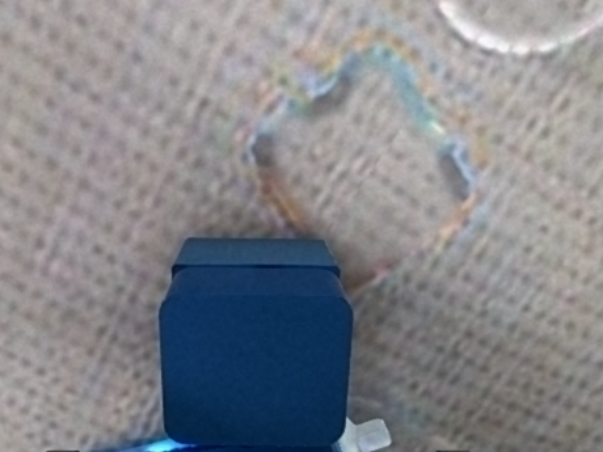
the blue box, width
Maybe 61 millimetres.
